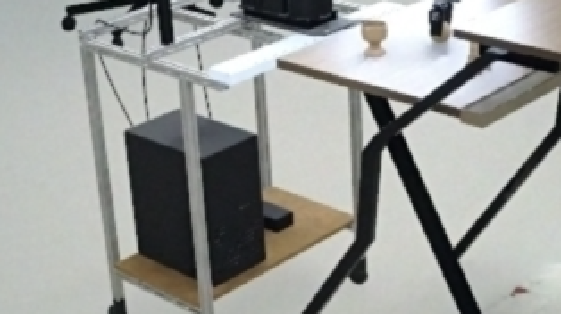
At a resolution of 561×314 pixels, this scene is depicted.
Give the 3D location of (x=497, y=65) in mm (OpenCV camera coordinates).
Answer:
(382, -162, 2230)

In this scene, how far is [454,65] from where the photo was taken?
88.26 inches

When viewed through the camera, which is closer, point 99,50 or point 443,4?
point 443,4

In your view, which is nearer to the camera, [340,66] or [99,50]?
[340,66]

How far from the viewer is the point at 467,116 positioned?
6.726 ft

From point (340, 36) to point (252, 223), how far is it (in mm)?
495

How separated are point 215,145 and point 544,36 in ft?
2.820

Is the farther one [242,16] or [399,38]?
[242,16]

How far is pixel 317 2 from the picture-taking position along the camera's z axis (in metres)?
2.477

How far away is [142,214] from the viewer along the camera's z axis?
9.059 ft

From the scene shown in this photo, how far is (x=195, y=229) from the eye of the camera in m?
2.542

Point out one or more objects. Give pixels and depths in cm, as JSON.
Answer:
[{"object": "wooden cup", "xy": [377, 34], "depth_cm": 228.0}]

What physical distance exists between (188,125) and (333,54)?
0.320 meters

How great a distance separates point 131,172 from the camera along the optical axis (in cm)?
273.5

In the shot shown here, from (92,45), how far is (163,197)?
0.354 metres

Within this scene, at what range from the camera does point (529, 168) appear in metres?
2.810

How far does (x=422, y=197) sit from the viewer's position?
85.99 inches

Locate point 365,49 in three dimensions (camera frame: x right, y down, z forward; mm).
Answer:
(157, -199, 2346)
